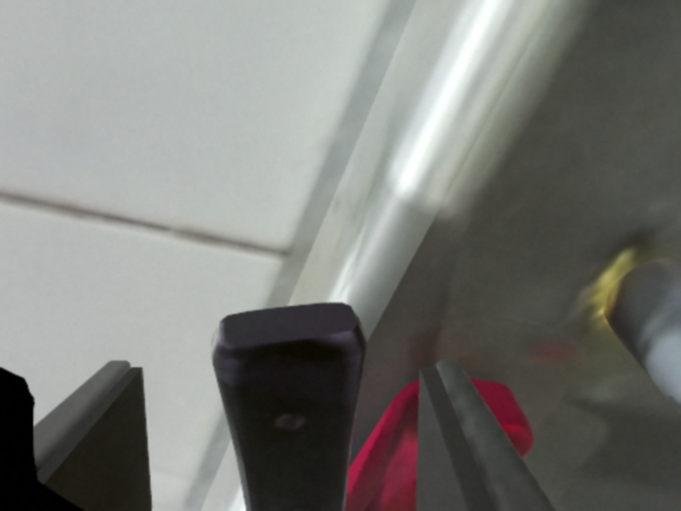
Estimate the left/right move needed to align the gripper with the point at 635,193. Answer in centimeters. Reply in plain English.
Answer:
The TCP must translate sideways to align with the point at 635,193, by 8.1 centimeters to the right.
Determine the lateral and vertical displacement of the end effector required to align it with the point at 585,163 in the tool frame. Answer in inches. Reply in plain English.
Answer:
The sideways and vertical offset from the gripper's axis to the point at 585,163 is 2.6 inches to the right and 1.9 inches up.
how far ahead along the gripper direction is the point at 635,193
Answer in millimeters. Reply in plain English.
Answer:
The fingertips would draw level with the point at 635,193 after a forward move of 44 millimeters.
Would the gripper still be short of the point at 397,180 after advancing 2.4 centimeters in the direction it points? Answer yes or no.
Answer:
Yes
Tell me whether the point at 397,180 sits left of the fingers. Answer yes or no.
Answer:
No
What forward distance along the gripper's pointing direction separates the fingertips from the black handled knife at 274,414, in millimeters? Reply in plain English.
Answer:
To be level with the black handled knife at 274,414, the gripper must still advance 9 millimeters.
